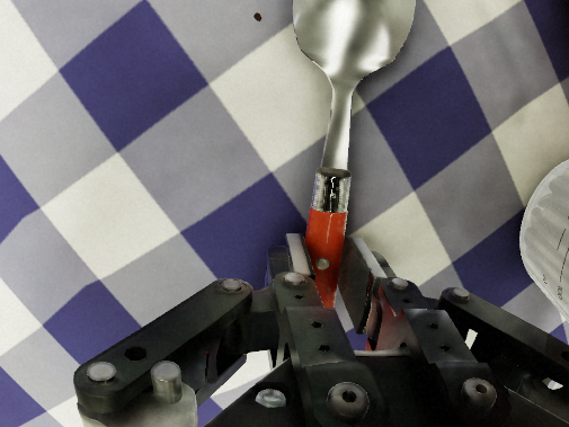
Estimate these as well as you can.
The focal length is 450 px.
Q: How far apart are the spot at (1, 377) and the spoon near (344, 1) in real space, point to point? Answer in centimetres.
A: 23.9
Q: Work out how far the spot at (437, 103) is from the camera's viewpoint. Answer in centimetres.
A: 16.4
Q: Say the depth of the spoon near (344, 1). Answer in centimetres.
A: 13.9
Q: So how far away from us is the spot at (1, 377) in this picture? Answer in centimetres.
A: 19.2
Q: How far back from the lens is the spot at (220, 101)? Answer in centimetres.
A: 15.7
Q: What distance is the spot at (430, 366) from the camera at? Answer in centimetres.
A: 8.5
